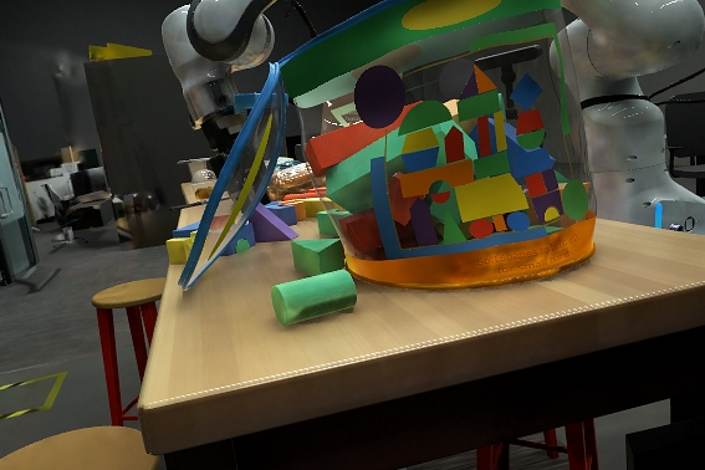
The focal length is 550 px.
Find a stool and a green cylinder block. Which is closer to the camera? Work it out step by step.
Stool: pixel (119, 296), depth ≈ 208.2 cm
Green cylinder block: pixel (316, 301), depth ≈ 50.5 cm
Depths: 50.5 < 208.2
Answer: green cylinder block
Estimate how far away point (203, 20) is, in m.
0.79
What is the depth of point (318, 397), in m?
0.41
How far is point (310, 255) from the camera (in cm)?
66.0
